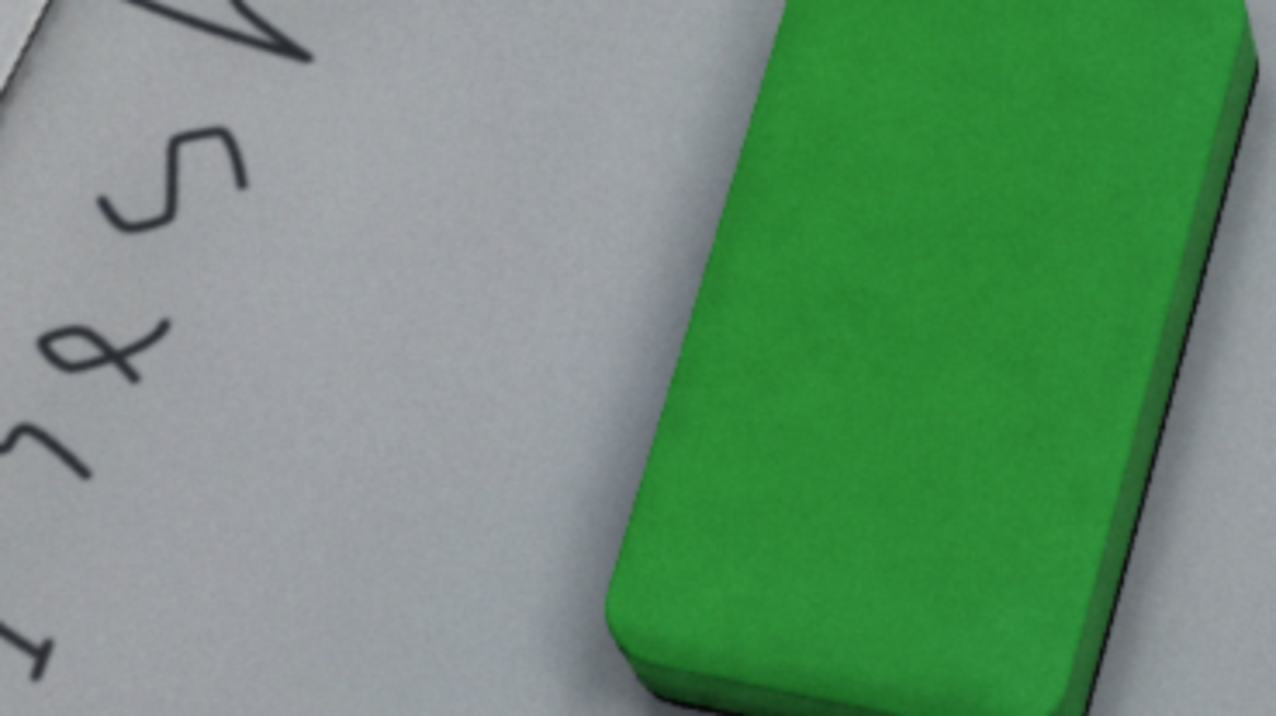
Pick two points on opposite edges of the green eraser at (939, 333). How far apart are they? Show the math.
Physical size ≈ 5.8 cm
Edges: (705, 271), (1172, 395)
Size in the image = √((1172 − 705)² + (395 − 271)²) = 483 px
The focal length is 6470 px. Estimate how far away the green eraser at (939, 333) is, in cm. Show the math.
Depth = focal length × physical size / size in the image = 6470 × 5.8 / 483 = 77.7 cm
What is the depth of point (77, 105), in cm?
82.1
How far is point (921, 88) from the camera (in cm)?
79.5
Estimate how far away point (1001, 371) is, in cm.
77.8
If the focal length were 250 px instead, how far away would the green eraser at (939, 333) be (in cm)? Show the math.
Depth = focal length × physical size / size in the image = 250 × 5.8 / 483 = 3.0 cm
